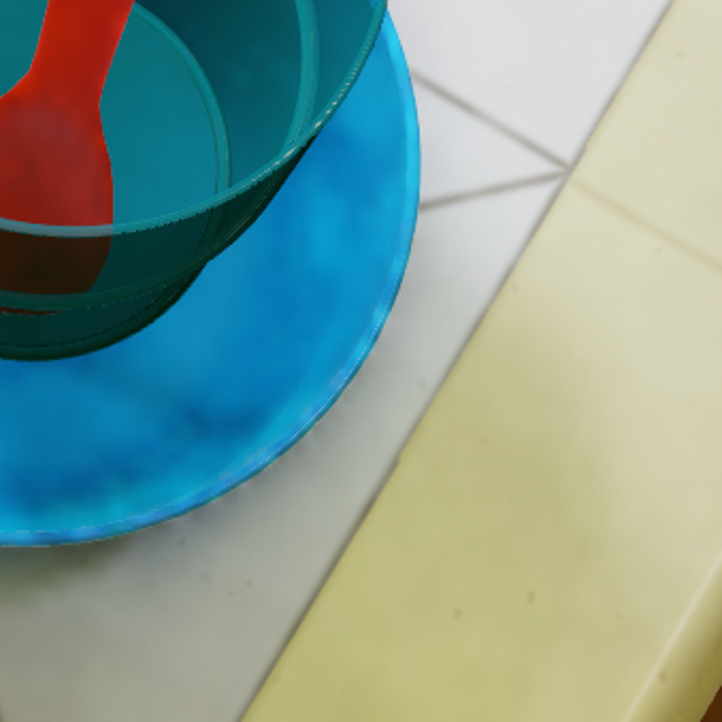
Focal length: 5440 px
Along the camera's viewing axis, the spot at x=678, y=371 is 33.3 inches out.
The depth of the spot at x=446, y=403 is 33.2 inches.
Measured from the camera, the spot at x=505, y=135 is 33.6 inches away.
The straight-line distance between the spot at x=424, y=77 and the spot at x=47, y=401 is 3.1 inches.
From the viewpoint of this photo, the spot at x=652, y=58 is 33.8 inches away.
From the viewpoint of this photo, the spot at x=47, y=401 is 32.9 inches away.
